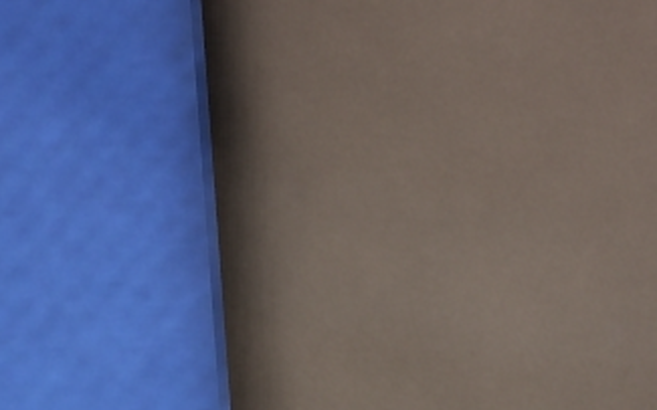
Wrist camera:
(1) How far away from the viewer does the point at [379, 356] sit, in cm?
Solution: 20
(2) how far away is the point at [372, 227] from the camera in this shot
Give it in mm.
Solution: 202
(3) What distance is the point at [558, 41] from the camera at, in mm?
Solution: 203
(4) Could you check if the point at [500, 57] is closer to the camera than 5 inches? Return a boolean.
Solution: false
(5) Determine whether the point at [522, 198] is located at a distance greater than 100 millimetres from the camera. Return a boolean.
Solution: true
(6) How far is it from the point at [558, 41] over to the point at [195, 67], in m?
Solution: 0.04
